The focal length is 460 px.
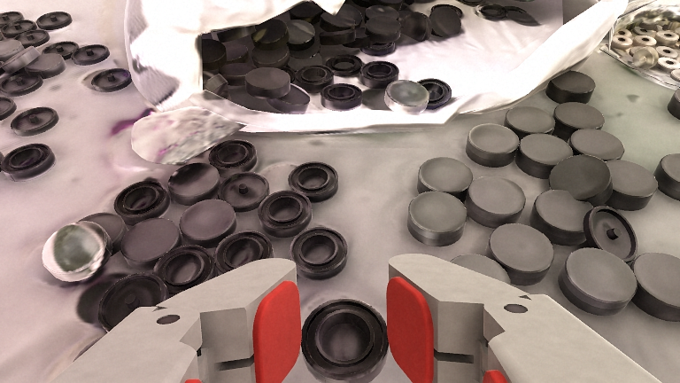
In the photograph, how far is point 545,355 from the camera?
0.318 feet

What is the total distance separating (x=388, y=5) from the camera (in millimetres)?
458

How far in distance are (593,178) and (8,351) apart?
0.339 m

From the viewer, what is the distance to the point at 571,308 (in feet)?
0.787

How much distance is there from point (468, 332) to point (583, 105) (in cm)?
28.3

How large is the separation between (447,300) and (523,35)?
0.397 m

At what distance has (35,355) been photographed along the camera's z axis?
9.08 inches

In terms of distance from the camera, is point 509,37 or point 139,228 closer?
point 139,228

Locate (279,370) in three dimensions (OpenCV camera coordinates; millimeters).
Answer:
(-19, 57, 147)

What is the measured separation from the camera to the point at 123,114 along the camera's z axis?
0.381 metres

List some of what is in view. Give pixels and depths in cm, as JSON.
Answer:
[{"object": "dark grey disc", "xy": [429, 219], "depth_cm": 27.0}, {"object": "open black cup", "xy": [312, 175], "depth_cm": 31.7}]

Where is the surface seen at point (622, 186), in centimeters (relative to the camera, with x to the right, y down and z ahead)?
(17.5, -0.3, 28.4)

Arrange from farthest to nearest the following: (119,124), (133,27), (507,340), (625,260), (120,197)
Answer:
(133,27), (119,124), (120,197), (625,260), (507,340)

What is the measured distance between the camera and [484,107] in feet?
1.141

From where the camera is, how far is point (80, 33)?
49.5cm

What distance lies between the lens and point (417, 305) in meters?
0.138

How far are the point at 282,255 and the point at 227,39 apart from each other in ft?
0.721

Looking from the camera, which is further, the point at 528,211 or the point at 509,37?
the point at 509,37
